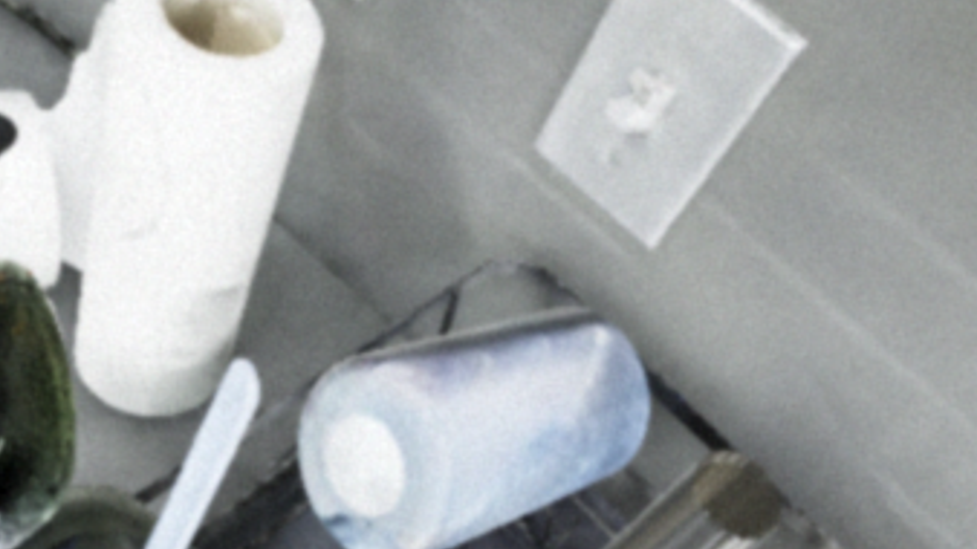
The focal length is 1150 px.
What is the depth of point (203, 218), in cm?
40.9
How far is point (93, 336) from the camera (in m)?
0.478
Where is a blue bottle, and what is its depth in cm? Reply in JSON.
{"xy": [403, 460], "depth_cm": 37.6}
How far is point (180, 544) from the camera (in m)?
0.311
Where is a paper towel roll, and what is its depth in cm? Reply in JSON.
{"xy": [169, 44], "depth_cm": 36.0}
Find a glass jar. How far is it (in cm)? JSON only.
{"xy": [695, 521], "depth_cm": 40.8}
